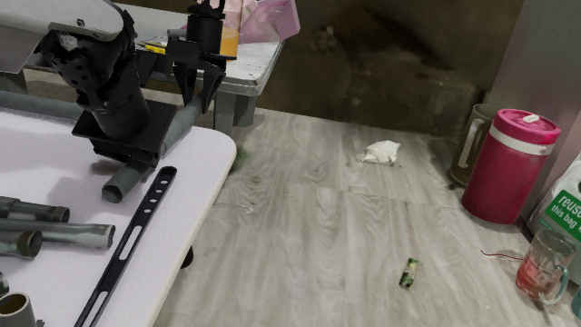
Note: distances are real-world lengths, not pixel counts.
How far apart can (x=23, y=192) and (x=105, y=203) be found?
9.8cm

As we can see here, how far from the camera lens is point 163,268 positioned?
450mm

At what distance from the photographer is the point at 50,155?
0.604 m

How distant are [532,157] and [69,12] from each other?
0.932 m

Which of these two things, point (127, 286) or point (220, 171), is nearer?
point (127, 286)

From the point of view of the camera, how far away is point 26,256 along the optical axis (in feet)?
1.407

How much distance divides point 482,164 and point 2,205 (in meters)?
0.942

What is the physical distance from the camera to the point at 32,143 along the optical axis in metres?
0.626

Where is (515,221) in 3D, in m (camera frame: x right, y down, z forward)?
(0.540, 0.139, 1.074)

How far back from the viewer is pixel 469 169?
115.9 centimetres

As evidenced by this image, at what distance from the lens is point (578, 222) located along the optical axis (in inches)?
35.07

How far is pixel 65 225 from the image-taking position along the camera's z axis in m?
0.456

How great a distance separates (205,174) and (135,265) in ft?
0.618

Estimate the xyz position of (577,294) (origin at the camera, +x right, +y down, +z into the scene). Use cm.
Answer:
(53.0, 24.2, 82.4)

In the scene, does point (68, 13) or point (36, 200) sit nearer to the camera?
point (68, 13)

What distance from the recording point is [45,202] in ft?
1.699

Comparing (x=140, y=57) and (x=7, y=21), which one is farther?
(x=140, y=57)
